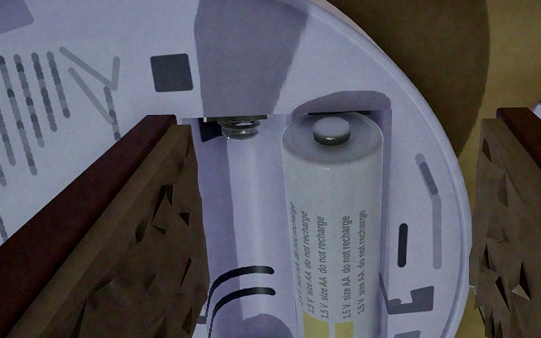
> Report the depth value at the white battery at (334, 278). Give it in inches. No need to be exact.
The depth is 3 in.
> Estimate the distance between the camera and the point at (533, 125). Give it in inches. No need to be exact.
Around 2 in.
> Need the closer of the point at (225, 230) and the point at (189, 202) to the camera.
The point at (189, 202) sits closer.
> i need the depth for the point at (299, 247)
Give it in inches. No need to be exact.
3 in, roughly.
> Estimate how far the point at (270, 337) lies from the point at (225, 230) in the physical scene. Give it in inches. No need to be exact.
Around 1 in, point to point.
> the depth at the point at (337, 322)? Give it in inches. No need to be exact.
Depth: 4 in.
